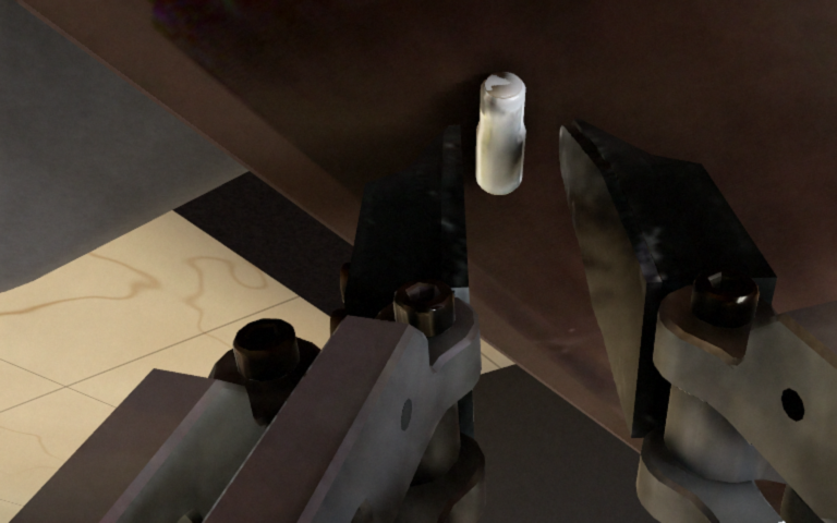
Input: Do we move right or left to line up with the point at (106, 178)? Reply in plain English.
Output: Left, that's it.
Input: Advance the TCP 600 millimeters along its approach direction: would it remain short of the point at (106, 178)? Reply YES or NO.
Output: NO
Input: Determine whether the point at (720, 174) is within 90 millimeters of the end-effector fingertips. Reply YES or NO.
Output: YES
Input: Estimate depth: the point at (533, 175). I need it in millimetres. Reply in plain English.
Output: Looks like 149 millimeters.
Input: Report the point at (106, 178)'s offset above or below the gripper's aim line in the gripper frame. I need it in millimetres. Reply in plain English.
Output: The gripper should go 141 millimeters down.
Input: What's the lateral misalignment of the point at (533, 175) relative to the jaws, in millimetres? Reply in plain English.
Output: 6 millimeters right, approximately.
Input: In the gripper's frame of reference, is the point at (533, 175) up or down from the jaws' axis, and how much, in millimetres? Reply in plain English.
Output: 12 millimeters down.
